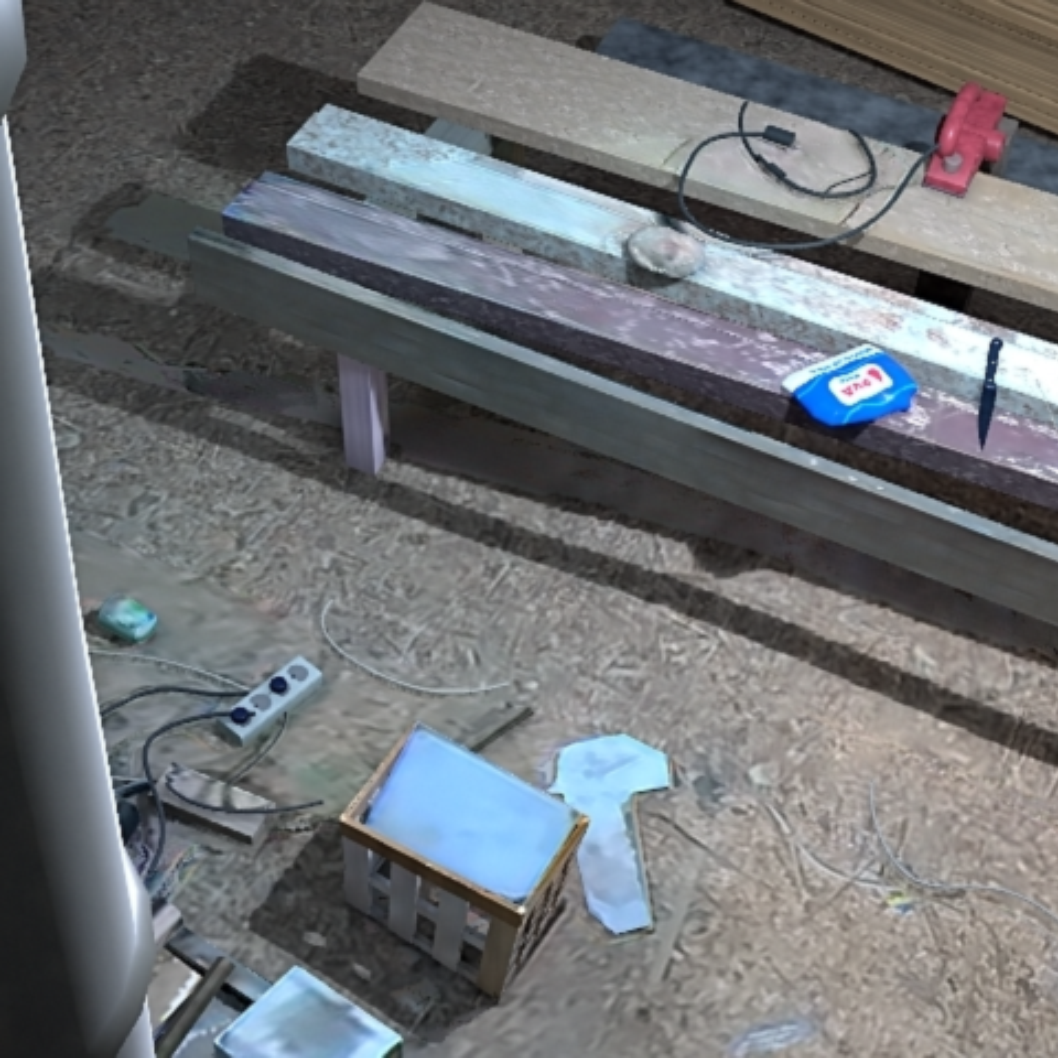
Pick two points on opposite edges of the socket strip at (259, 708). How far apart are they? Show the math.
Real size: about 18.2 cm
Edge pixels: (225, 736), (313, 665)
Apparent size = sqrt((313 - 225)^2 + (736 - 665)^2) = 113 px
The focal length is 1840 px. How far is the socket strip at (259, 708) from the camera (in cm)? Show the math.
Distance = focal length * real size / apparent size = 1840 * 18.2 / 113 = 296.4 cm
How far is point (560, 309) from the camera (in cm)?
281.3
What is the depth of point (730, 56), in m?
3.91
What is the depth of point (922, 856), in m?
2.91
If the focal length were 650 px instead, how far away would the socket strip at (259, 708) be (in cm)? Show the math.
Distance = focal length * real size / apparent size = 650 * 18.2 / 113 = 104.7 cm
